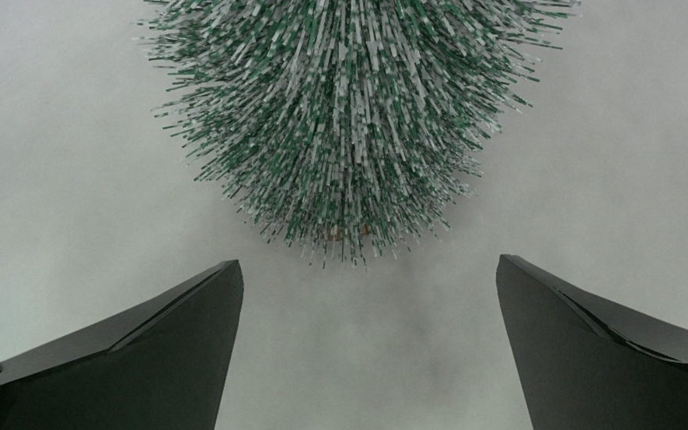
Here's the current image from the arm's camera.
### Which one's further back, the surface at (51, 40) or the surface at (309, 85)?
The surface at (51, 40).

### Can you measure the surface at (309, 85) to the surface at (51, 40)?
0.240 m.

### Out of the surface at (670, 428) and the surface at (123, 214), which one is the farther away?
The surface at (123, 214).

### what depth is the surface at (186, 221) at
0.244 m.

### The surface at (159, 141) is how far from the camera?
0.261 m.

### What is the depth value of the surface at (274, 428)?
0.209 m.

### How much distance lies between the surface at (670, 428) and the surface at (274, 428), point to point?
0.177 m.

